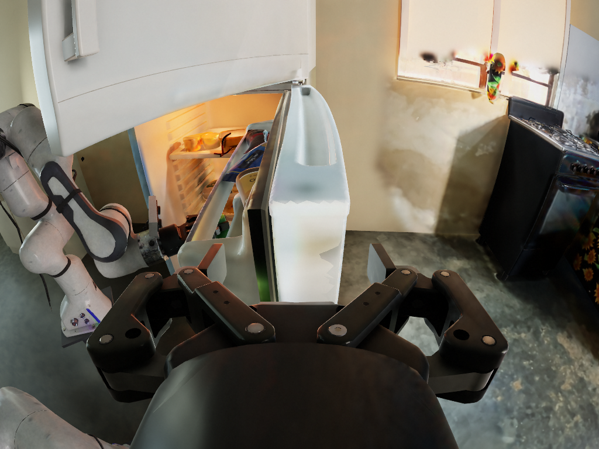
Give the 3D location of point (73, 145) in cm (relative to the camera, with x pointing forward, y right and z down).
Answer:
(21.4, -22.3, -7.8)

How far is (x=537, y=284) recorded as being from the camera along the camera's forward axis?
136.3 centimetres

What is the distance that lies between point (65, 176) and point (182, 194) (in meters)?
0.70

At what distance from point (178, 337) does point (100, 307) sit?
1.647 ft

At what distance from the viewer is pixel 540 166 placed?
1.06 meters

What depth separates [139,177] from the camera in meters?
0.89

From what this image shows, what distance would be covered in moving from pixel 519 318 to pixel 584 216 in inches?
28.69

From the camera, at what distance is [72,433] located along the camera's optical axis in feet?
0.72

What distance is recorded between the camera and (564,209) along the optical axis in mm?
1050

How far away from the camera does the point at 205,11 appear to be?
289 mm

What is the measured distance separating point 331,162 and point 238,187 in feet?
0.58

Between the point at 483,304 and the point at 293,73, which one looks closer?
the point at 293,73

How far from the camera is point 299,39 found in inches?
21.34

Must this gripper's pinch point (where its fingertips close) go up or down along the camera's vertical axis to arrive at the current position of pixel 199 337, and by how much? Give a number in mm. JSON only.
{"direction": "down", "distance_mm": 20}

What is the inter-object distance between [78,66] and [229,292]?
26.1 centimetres

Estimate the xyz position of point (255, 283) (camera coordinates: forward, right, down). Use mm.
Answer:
(268, -42, 57)

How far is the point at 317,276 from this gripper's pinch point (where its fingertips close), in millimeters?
29

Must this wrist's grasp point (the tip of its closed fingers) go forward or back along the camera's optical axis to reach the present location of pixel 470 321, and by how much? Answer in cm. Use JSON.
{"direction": "back", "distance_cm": 9.9}

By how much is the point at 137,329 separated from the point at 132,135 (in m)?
0.93

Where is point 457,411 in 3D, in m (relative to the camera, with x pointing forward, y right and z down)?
(0.858, 0.639, 0.757)

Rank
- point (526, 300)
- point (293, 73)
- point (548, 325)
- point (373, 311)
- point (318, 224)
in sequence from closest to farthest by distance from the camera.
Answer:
point (373, 311) → point (318, 224) → point (293, 73) → point (548, 325) → point (526, 300)

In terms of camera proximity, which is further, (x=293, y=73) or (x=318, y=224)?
(x=293, y=73)

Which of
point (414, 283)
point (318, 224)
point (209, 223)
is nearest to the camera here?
point (414, 283)

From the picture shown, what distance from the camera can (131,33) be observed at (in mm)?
216

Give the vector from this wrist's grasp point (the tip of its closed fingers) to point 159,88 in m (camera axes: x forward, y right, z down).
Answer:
(0.097, -0.161, -0.176)

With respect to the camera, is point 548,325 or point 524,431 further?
point 548,325

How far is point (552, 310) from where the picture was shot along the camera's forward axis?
3.888 feet
